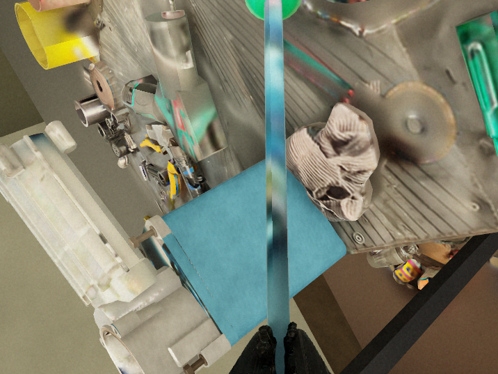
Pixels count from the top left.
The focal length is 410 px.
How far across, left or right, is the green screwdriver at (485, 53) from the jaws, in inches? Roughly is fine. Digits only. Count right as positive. 5
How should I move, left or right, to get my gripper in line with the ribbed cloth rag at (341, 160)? right
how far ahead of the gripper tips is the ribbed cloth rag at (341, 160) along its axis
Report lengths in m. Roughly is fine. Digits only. 0.25
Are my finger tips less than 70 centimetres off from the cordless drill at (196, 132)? yep
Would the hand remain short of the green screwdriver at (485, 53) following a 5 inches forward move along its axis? yep
